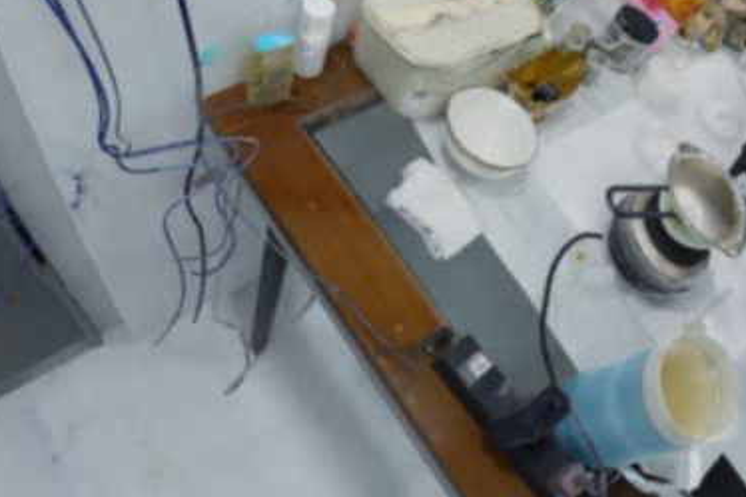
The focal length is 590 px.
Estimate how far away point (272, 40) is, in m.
0.576
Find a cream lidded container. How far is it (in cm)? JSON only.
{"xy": [415, 34], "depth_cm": 58.8}
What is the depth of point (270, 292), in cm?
89.6
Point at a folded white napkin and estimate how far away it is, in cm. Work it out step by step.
Position in the image: (441, 226)
Edges: (401, 171), (466, 245)
Span in the image = √((466 − 401)² + (245 − 171)²) = 98 px
Physical span ≈ 11.0 cm
Depth = focal length × physical span ÷ span in the image = 590 × 11.0 ÷ 98 = 66.2 cm
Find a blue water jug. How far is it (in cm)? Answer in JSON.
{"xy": [631, 428], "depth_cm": 44.5}
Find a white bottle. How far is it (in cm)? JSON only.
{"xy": [312, 52], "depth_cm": 64.1}
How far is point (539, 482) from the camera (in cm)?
50.4
